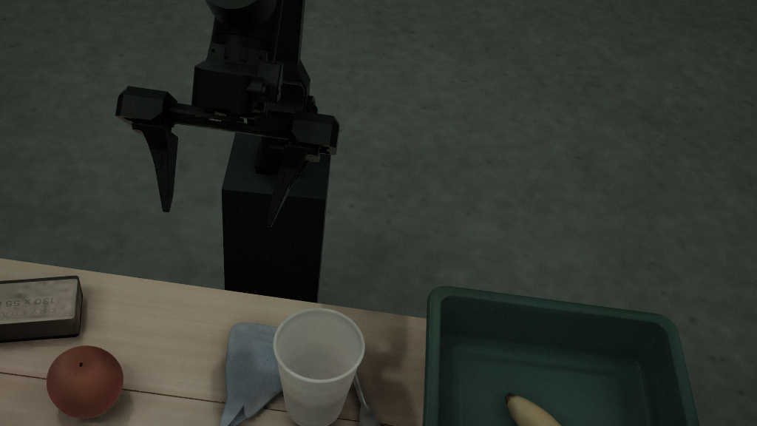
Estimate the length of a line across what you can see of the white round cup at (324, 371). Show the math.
Real size: about 12.2 cm
Edge pixels: (310, 308), (335, 419)
Size in pixels = sqrt((335 - 310)^2 + (419 - 308)^2) = 114 px
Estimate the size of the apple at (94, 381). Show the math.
Real size: about 7.2 cm
Edge pixels: (46, 381), (123, 381)
Size in pixels = 123 - 46 = 77 px
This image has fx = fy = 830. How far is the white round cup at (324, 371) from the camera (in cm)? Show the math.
Distance = focal length * real size / size in pixels = 830 * 12.2 / 114 = 88.8 cm
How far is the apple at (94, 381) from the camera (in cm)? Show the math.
Distance = focal length * real size / size in pixels = 830 * 7.2 / 77 = 77.6 cm
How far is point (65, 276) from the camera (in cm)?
92.6
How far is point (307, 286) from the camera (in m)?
1.238
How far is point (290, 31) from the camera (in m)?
1.006
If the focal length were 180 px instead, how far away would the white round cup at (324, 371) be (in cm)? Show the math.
Distance = focal length * real size / size in pixels = 180 * 12.2 / 114 = 19.3 cm
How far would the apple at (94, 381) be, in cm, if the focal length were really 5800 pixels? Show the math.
Distance = focal length * real size / size in pixels = 5800 * 7.2 / 77 = 542.3 cm
